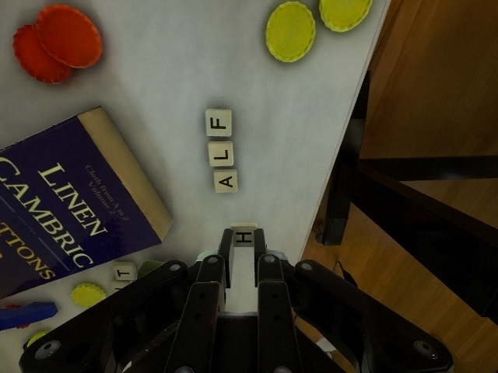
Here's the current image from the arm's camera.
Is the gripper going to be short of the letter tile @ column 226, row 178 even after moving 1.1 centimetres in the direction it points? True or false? true
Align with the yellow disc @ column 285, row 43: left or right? right
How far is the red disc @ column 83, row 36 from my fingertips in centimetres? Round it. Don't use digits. seventeen centimetres
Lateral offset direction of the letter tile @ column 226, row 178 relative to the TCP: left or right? left
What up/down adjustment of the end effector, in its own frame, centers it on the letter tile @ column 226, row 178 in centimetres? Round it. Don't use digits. up: four centimetres
